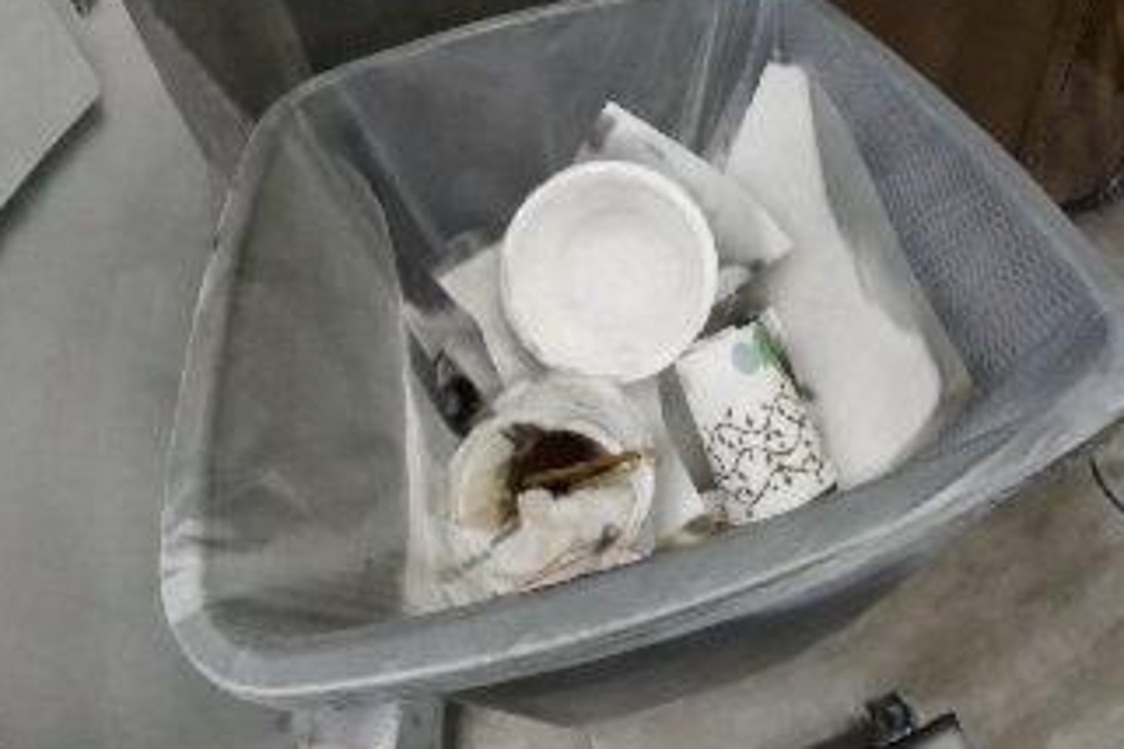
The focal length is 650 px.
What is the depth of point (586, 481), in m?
0.419
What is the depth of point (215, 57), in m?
0.498
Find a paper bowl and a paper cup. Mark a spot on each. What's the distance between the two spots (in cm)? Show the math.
Paper bowl: pixel (579, 295), depth ≈ 50.3 cm
Paper cup: pixel (737, 397), depth ≈ 39.6 cm
Difference across the image ≈ 13.0 cm
Depth difference = 50.3 - 39.6 = 10.7 cm
Distance = √(difference across the image² + depth difference²) = √(13.0² + 10.7²) = 16.8 cm
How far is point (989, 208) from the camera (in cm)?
27.5
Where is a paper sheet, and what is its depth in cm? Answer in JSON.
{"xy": [772, 197], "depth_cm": 45.3}
